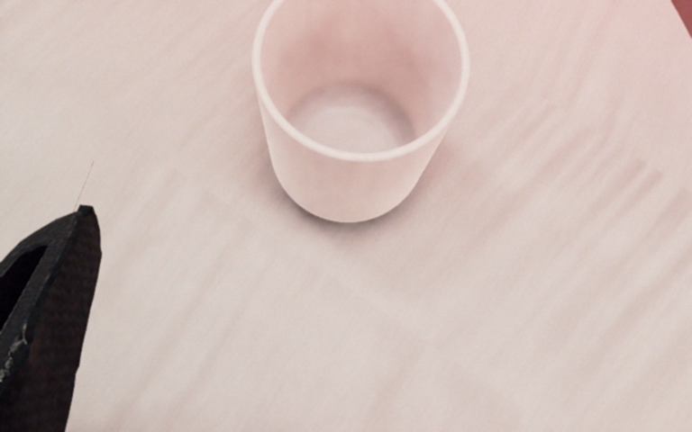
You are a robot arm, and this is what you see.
Prompt: Determine how far the end effector tips are from the cup at (347, 70). Measure in cm.
Response: around 24.8 centimetres

Prompt: Which sits nearest the claw tips: pixel (538, 425) or pixel (598, 87)?
Response: pixel (538, 425)

Prompt: Pixel (687, 42), left or right of the fingertips, and how much? Measure in cm.
Response: right: 15.3 centimetres

Prompt: How much more must the gripper move forward for its fingers to be level with pixel (687, 42)? Measure in cm.
Response: around 28.1 centimetres

